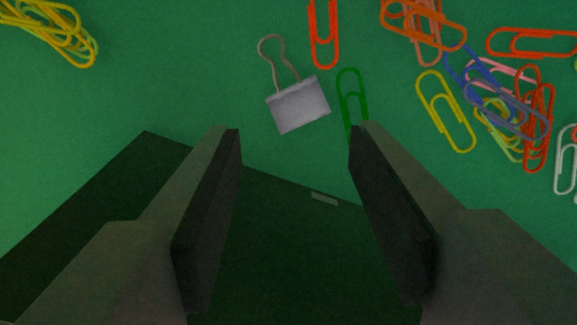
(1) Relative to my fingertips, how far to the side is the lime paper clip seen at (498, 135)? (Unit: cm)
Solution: 6.7 to the right
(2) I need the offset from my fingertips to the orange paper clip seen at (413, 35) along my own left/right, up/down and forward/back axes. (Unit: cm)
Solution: 3.3 to the right / 2.6 up / 1.6 forward
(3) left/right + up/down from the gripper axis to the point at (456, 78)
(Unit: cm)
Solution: 4.9 to the right / 1.4 up
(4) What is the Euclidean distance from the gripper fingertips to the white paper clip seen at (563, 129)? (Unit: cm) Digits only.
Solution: 9.1
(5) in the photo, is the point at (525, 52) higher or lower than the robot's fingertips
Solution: Higher
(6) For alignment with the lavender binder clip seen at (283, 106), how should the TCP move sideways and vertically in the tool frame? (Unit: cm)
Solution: 0.3 to the left / 0.7 up
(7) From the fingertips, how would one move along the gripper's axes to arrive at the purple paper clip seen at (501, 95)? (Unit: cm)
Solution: 6.2 to the right / 1.0 up / 1.5 forward
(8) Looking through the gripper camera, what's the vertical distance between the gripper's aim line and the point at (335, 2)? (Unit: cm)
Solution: 3.5 up
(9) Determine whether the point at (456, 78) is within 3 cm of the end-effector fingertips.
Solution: No
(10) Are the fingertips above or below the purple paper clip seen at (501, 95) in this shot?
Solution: Below
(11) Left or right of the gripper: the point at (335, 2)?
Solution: right
